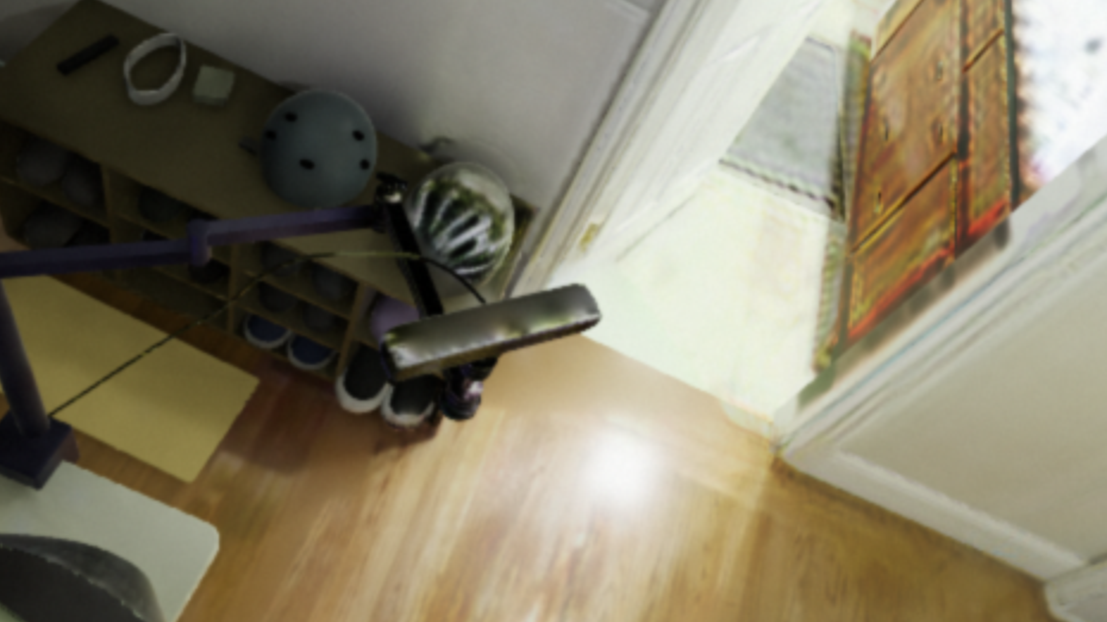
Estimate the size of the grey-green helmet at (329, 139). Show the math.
Real size ≈ 22.7 cm
Edges: (271, 191), (364, 110)
Size in pixels = √((364 - 271)² + (191 - 110)²) = 123 px
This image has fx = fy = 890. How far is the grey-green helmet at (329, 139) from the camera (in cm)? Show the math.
Distance from the camera = focal length × real size / size in pixels = 890 × 22.7 / 123 = 164.3 cm
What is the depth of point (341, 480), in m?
1.868
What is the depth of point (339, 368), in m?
1.888
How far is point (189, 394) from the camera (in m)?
1.862
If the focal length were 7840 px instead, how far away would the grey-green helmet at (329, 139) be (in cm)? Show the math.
Distance from the camera = focal length × real size / size in pixels = 7840 × 22.7 / 123 = 1446.9 cm
